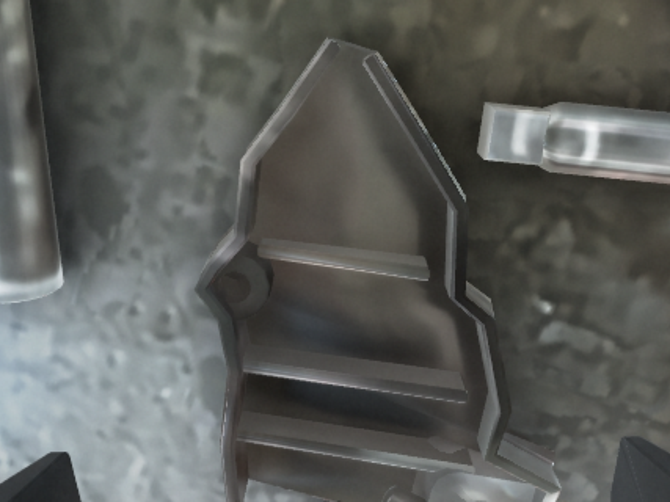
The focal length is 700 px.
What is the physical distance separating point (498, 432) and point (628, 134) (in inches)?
2.89

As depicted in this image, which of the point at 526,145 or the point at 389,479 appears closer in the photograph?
the point at 526,145

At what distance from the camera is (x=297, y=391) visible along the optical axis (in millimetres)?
183

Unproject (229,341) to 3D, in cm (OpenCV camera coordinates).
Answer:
(-2.5, 2.1, 16.6)

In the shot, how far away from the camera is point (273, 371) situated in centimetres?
17.0

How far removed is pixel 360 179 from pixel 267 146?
24 mm

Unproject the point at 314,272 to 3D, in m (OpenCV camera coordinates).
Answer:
(-0.005, 0.005, 0.173)

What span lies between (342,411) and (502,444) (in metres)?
0.041

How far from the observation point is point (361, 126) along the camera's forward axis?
0.164 m

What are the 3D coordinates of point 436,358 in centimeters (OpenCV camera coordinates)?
(2.5, 2.6, 17.1)

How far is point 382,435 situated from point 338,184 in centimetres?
6.4

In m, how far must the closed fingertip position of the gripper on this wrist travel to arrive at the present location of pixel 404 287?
0.062

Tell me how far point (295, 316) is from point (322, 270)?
0.56 inches

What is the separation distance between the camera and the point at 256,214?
0.570 ft

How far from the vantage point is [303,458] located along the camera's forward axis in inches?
7.51

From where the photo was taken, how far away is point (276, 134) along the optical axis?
155 mm

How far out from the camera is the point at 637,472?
106 millimetres

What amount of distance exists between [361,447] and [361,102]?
0.083 metres

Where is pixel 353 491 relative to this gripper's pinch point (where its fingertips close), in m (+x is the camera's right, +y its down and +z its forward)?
(0.003, 0.028, 0.073)

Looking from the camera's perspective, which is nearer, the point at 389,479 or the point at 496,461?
the point at 496,461

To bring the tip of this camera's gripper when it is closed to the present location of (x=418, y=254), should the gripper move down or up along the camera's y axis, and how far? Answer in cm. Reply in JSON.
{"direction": "up", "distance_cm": 3.6}

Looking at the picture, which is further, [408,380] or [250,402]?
[250,402]

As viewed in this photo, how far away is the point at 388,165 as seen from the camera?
0.165 m

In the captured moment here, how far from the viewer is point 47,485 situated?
4.13 inches

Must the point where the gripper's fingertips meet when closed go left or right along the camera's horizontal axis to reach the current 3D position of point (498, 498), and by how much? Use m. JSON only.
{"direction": "right", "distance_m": 0.037}
